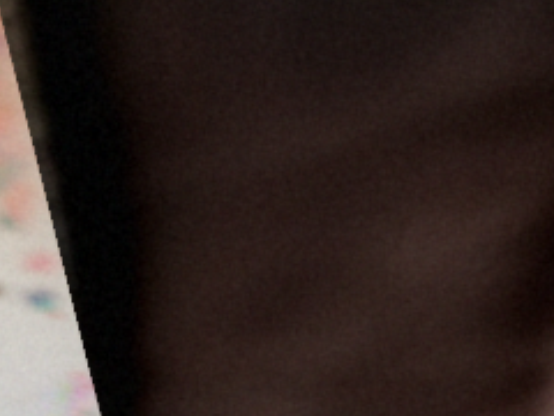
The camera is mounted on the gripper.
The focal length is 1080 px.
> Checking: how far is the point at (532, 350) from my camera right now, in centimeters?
15.0 centimeters
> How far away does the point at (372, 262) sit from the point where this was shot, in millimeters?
136 millimeters
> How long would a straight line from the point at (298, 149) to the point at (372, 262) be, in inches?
0.9 inches
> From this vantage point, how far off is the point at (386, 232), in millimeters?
131 millimeters
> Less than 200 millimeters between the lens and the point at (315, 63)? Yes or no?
yes
